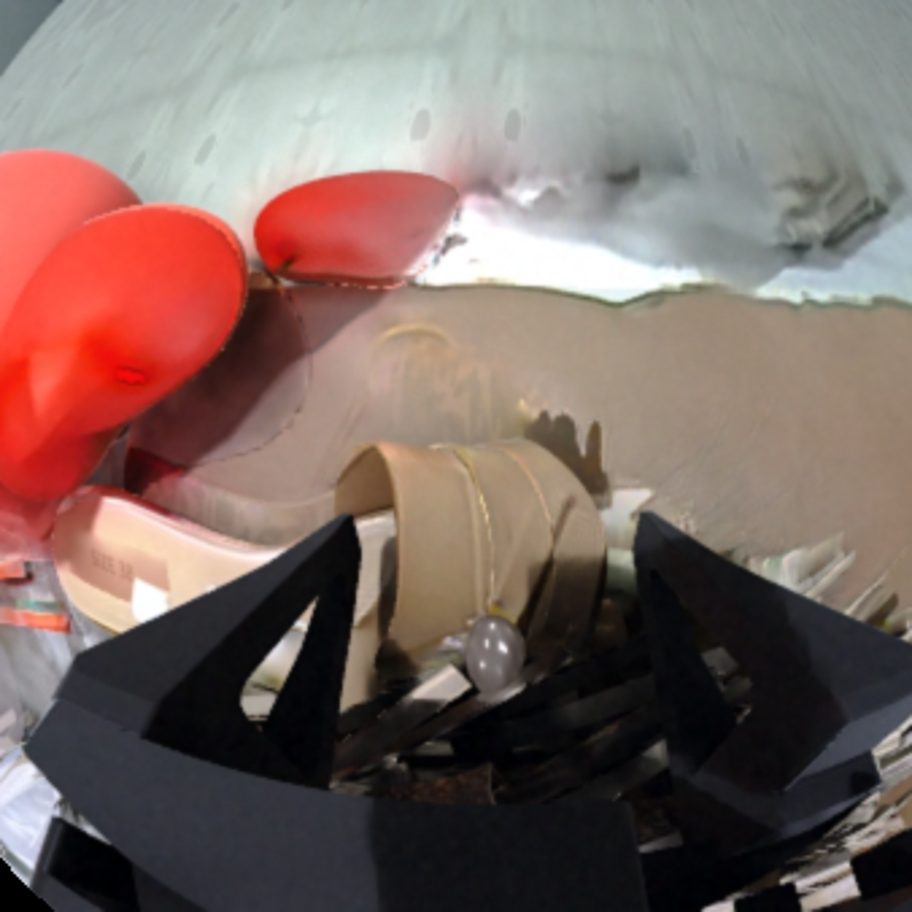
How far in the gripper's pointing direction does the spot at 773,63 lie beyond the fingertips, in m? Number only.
0.187
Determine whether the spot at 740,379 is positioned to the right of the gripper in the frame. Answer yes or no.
Yes
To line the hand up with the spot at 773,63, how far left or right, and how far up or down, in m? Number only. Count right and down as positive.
[0.168, -0.169]
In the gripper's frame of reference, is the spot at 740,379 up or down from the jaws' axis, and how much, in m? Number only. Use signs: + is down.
-0.015
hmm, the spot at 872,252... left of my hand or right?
right
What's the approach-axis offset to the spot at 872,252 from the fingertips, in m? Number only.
0.100
